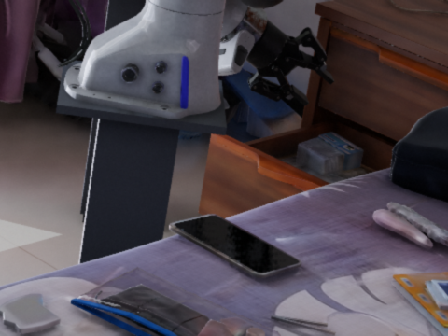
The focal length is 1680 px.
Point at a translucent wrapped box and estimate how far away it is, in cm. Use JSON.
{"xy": [318, 154], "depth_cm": 303.6}
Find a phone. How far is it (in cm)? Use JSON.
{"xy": [245, 248], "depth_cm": 198.1}
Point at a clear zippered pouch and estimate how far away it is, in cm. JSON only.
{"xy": [132, 282], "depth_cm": 182.1}
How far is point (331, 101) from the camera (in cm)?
311.9
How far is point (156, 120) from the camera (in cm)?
231.2
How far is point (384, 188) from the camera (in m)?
2.251
